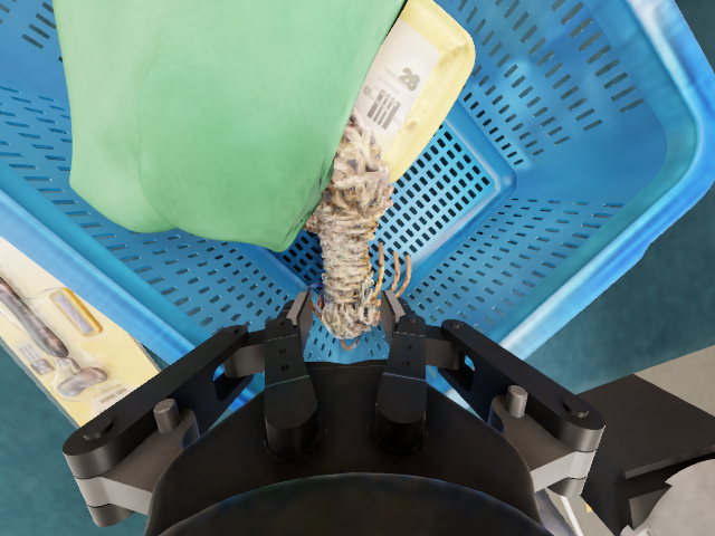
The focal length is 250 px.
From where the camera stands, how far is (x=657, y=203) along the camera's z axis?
116mm

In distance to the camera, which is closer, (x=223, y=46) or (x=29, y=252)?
(x=223, y=46)

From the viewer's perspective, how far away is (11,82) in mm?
141

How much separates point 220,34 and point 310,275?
158mm

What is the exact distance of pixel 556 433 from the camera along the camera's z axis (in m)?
0.065

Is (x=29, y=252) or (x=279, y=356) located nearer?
(x=279, y=356)

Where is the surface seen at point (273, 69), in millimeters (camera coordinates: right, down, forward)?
(-27, -63, 78)

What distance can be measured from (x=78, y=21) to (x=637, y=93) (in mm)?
226

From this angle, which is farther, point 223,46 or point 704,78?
point 704,78

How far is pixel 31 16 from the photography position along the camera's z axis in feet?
0.458

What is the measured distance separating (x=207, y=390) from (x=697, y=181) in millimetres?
228

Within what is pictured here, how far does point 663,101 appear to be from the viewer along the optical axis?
113 mm

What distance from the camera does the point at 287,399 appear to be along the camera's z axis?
0.199 ft

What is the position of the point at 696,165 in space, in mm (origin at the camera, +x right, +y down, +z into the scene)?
(156, -47, 113)

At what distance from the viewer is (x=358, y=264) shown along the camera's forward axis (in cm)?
18.5

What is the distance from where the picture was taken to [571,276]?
0.400 ft

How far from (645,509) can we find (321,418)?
43.0 cm

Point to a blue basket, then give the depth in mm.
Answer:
[669, 75], 107 mm
